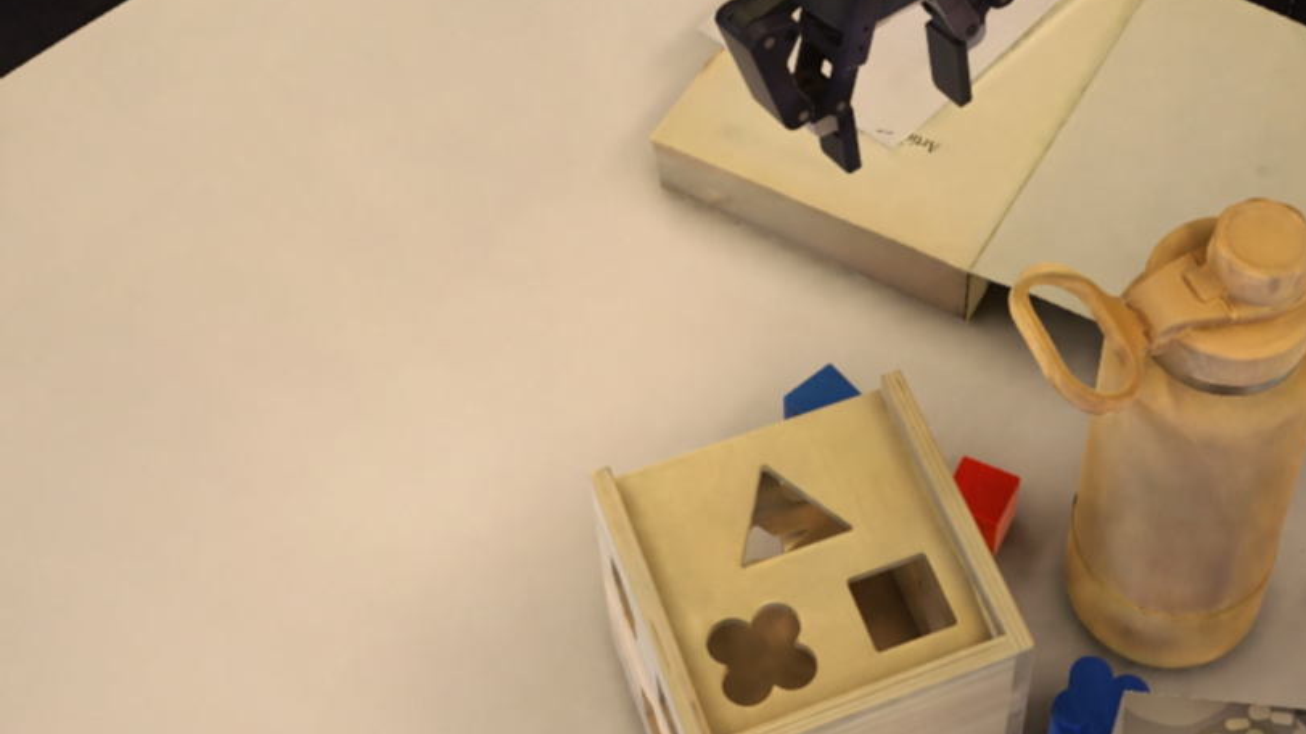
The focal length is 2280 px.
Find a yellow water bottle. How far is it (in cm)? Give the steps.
Pixel: (1189, 507)
Edge pixels: (1084, 447), (1288, 506)
Size in the image = √((1288 − 1084)² + (506 − 447)²) = 212 px
Real size ≈ 8.8 cm
Depth = focal length × real size ÷ size in the image = 2280 × 8.8 ÷ 212 = 94.6 cm
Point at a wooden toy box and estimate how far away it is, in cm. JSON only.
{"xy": [915, 696], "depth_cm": 88.1}
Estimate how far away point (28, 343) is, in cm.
115.5
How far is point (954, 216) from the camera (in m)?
1.15
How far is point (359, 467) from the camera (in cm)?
110.7
